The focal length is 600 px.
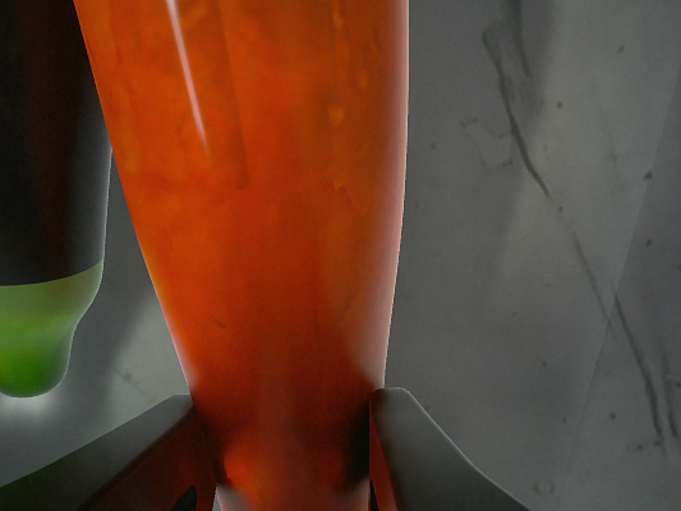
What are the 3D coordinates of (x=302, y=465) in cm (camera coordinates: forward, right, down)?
(8.3, -0.5, 2.9)

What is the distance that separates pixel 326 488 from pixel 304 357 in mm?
25

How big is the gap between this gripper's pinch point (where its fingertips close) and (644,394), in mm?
78

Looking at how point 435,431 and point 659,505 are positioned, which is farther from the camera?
point 659,505

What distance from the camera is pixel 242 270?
6.7cm

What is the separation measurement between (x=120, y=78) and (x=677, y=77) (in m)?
0.095

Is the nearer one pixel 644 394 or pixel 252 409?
pixel 252 409

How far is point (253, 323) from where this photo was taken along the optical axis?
0.070 metres

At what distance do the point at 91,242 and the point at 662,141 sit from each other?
0.334 ft

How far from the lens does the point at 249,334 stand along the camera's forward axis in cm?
7.1

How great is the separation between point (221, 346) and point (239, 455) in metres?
0.019

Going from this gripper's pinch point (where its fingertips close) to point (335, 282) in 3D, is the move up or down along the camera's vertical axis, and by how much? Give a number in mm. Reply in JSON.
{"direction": "up", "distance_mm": 24}

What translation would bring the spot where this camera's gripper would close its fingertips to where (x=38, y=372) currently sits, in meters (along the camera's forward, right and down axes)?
(0.015, -0.046, -0.007)

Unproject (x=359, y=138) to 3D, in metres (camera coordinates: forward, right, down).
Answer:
(0.064, 0.002, -0.012)

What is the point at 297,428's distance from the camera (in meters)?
0.079

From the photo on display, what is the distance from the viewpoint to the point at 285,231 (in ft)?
0.212

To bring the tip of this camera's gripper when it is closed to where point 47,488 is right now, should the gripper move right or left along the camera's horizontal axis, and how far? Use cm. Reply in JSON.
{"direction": "left", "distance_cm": 1.8}

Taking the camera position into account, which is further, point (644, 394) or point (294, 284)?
point (644, 394)

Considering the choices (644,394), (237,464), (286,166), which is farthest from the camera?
(644,394)

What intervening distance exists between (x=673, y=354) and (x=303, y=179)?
9.7 centimetres

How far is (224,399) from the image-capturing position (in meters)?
0.077

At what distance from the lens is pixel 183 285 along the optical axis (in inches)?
2.78

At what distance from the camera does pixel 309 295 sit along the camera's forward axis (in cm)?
6.9

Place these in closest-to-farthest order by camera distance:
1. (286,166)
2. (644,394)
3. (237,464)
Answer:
(286,166)
(237,464)
(644,394)

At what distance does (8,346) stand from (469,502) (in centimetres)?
8.3

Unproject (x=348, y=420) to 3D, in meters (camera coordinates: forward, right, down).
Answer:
(0.084, 0.001, 0.023)

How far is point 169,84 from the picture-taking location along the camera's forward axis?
57 mm
